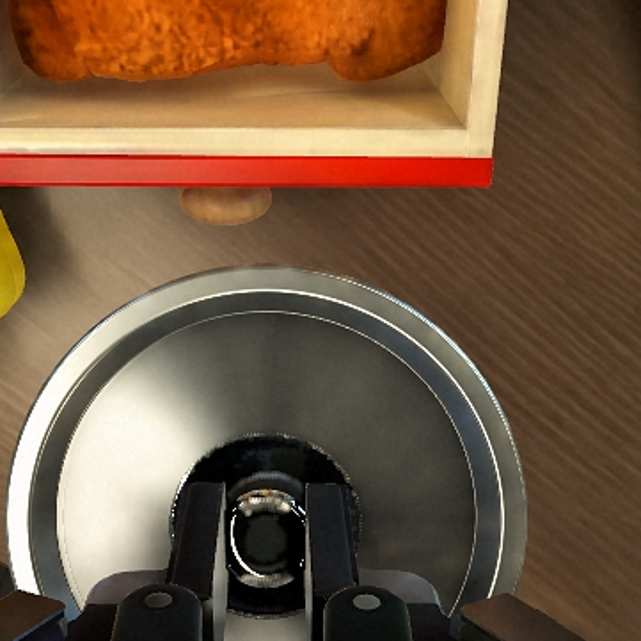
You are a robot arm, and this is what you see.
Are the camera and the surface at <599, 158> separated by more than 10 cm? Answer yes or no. Yes
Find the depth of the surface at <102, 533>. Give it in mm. About 193 mm
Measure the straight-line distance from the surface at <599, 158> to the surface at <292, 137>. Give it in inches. About 5.1 in
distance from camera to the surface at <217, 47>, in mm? About 228 mm
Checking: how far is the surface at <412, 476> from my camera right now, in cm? About 19.5 cm
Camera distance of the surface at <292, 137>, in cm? About 20.9 cm
